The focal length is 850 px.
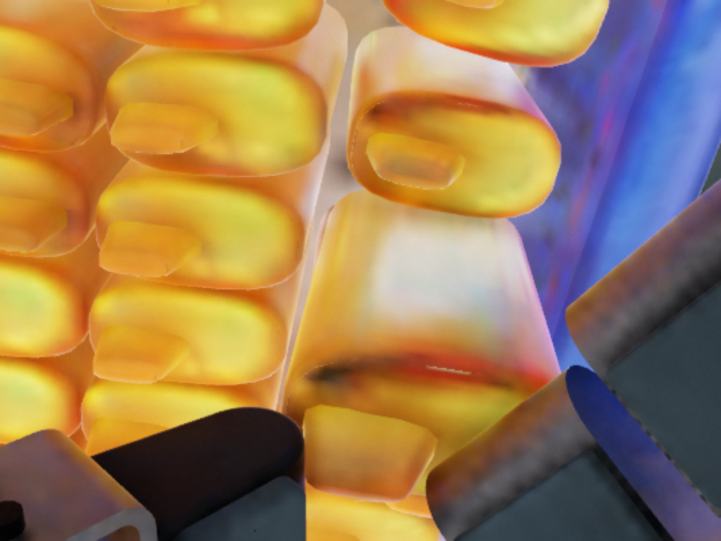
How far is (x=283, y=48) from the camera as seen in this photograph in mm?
165

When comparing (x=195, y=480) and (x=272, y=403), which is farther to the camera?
(x=272, y=403)

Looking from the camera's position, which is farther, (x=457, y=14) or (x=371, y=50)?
(x=371, y=50)

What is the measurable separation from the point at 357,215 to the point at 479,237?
0.077ft

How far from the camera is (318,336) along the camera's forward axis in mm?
121

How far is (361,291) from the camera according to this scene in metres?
0.13

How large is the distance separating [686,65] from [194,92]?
0.288 feet

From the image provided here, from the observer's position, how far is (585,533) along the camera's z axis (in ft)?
0.30

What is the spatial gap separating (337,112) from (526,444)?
150 millimetres

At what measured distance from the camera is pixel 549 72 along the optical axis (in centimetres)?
19.7

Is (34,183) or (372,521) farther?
(372,521)

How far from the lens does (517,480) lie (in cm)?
9.9

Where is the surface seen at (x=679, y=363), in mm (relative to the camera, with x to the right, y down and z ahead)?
(32, 9, 84)

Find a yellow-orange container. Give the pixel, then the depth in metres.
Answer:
(440, 153), 0.154 metres

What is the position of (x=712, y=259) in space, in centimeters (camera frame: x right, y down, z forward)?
(3.5, -0.1, 8.3)

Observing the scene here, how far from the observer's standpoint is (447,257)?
14.7cm

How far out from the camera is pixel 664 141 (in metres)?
0.15

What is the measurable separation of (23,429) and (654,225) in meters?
0.14
